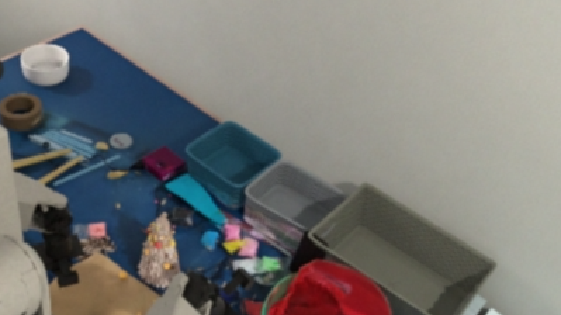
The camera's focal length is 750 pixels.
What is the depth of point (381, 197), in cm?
208.6
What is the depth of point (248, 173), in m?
2.248
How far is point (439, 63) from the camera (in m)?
1.834
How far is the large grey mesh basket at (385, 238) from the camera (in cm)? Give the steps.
Actual size: about 43.0 cm
Opposite edges: (331, 211), (466, 307)
Size in the image = sqrt((466 - 331)^2 + (307 - 211)^2) = 166 px
Depth = focal length * actual size / size in the image = 750 * 43.0 / 166 = 194.3 cm
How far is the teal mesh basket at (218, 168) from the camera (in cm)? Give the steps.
Actual size: about 21.6 cm
Opposite edges: (205, 189), (250, 131)
Size in the image = sqrt((250 - 205)^2 + (189 - 131)^2) = 73 px
Depth = focal length * actual size / size in the image = 750 * 21.6 / 73 = 221.9 cm
